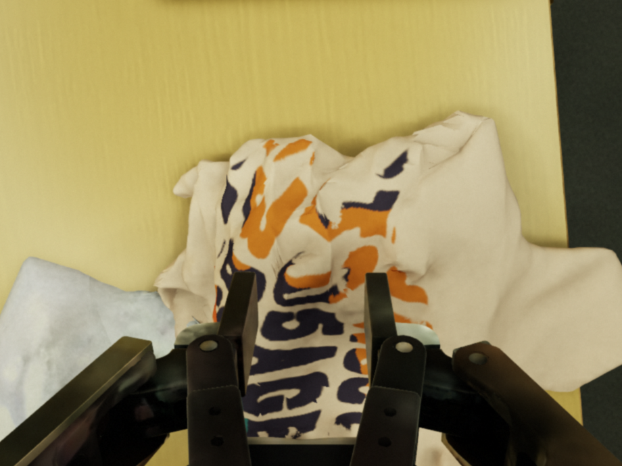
Report the depth value at the surface at (x=325, y=252). [meters] Answer in JSON.

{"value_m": 0.243}

Measure the straight-line distance from the surface at (x=154, y=339) to the surface at (x=115, y=48). [meters] Answer in JSON.

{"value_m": 0.154}

Find the distance between the surface at (x=576, y=152) and the camera. [meters] Answer in JSON.

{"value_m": 1.043}

Please compute the straight-line distance between the surface at (x=50, y=207) and the surface at (x=209, y=383). [meters] Answer in JSON.

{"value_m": 0.219}

Give the depth of the surface at (x=50, y=207) relative to the camera. [meters] Answer in JSON.

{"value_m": 0.326}

